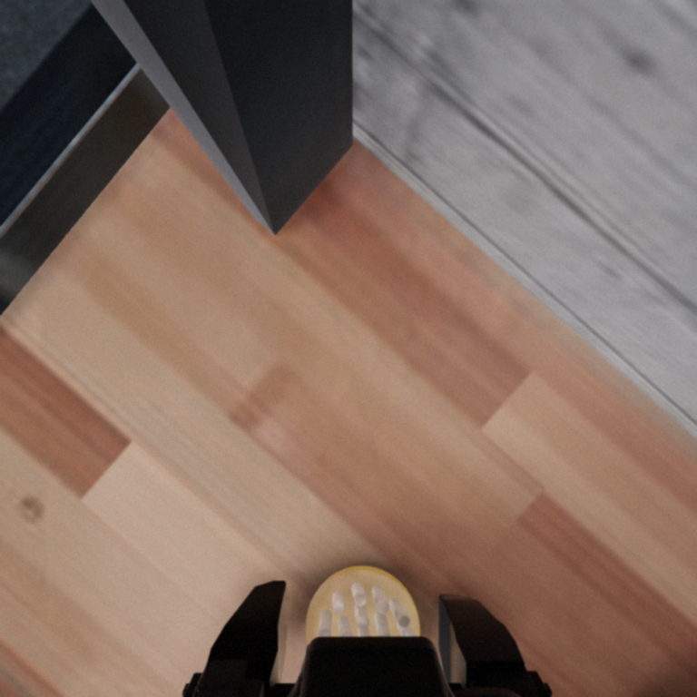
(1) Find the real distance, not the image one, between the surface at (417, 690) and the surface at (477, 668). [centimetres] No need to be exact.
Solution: About 4 cm, straight-line.
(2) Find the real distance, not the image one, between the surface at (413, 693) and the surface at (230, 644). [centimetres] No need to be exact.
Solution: About 7 cm, straight-line.
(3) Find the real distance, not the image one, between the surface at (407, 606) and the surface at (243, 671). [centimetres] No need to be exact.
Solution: About 6 cm, straight-line.
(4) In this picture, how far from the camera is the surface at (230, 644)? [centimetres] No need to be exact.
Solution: Close to 13 cm.
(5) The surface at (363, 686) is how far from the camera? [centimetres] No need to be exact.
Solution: The depth is 9 cm.
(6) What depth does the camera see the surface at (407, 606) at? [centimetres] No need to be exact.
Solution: Depth: 16 cm.
